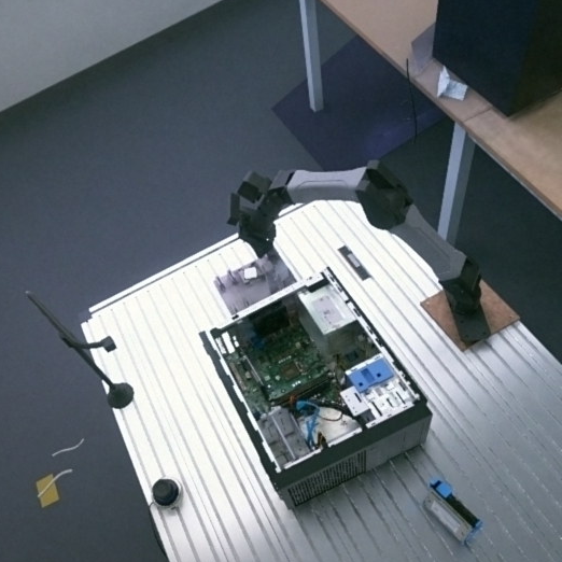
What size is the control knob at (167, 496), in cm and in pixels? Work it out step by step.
True size: about 7.7 cm
Edges: (167, 477), (167, 511)
Size in pixels = 511 - 477 = 34 px
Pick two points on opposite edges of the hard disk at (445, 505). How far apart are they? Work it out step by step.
True size: about 12.4 cm
Edges: (428, 488), (474, 534)
Size in pixels = sqrt((474 - 428)^2 + (534 - 488)^2) = 65 px
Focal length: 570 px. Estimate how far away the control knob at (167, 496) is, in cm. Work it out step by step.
Distance = focal length * true size / size in pixels = 570 * 7.7 / 34 = 129.1 cm
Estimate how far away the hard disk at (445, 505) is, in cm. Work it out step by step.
Distance = focal length * true size / size in pixels = 570 * 12.4 / 65 = 108.7 cm
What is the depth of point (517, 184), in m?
2.504
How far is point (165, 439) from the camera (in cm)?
143.8
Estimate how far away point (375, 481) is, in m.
1.269
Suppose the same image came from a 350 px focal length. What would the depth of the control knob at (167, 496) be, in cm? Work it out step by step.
Distance = focal length * true size / size in pixels = 350 * 7.7 / 34 = 79.3 cm
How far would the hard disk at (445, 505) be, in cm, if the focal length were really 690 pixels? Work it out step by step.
Distance = focal length * true size / size in pixels = 690 * 12.4 / 65 = 131.6 cm
